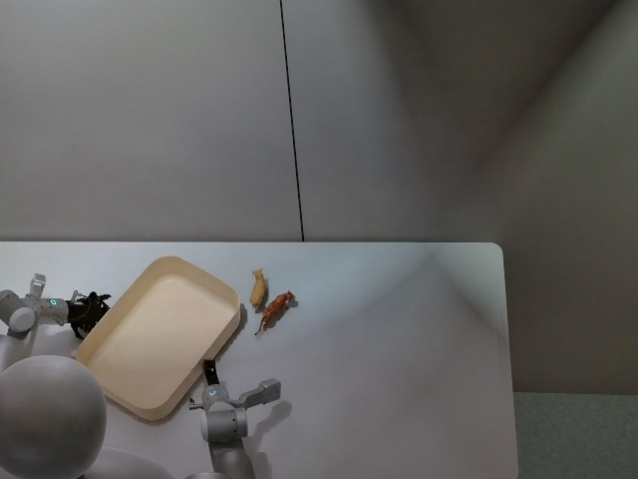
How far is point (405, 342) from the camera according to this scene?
8.421 ft

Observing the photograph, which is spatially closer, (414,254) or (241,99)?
(241,99)

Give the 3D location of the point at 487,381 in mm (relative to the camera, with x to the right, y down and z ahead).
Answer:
(369, 310, 2506)

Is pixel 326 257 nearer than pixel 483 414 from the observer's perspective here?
No

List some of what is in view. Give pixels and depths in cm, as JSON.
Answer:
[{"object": "orange tiger toy", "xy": [268, 313], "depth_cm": 256.3}, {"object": "yellow animal toy", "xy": [259, 283], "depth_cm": 260.6}, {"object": "beige storage box", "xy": [155, 308], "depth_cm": 263.9}]

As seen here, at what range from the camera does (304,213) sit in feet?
8.671

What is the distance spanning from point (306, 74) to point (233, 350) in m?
0.676

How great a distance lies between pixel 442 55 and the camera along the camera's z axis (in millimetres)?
2193

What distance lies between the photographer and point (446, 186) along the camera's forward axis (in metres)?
2.532

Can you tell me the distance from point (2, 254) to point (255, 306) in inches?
24.82

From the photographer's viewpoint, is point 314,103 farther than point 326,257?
No

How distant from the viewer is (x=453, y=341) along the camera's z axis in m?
2.563

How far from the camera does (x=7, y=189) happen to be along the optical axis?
103.29 inches

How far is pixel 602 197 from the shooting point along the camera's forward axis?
8.322 feet

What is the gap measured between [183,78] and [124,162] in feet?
1.055

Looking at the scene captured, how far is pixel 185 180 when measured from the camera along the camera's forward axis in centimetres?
256.1

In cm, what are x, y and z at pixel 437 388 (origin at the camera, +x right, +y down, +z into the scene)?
(25.8, 32.5, 250.1)

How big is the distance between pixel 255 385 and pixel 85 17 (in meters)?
0.876
